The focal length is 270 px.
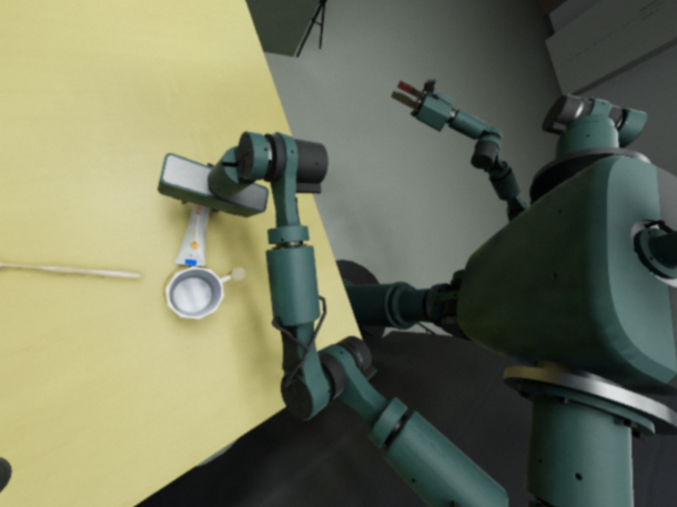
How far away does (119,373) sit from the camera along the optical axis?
43.6cm

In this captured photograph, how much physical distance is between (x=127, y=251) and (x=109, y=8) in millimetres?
487

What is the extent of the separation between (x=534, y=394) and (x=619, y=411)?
0.08 meters

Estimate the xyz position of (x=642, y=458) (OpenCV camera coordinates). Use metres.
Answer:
(0.666, 0.452, 0.600)

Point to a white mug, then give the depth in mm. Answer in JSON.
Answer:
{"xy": [200, 284], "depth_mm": 512}

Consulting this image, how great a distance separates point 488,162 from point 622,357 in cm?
54.7

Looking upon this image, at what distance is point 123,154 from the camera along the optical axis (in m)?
0.49

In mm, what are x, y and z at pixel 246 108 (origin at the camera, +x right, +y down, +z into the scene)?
(-221, -348, 638)

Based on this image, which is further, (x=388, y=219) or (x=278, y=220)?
(x=388, y=219)

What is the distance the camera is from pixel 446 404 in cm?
94.6

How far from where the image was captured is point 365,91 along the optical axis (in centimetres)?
196.1

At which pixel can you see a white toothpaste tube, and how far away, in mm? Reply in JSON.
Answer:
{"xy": [194, 253], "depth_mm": 501}

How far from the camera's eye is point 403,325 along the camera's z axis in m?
0.86

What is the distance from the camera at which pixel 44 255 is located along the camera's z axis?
412 millimetres

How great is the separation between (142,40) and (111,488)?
32.30 inches

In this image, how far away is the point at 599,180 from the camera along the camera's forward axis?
385 mm

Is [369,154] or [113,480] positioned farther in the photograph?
[369,154]

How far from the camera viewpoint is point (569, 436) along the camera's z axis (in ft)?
1.04

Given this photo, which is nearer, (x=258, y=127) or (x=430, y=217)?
(x=258, y=127)
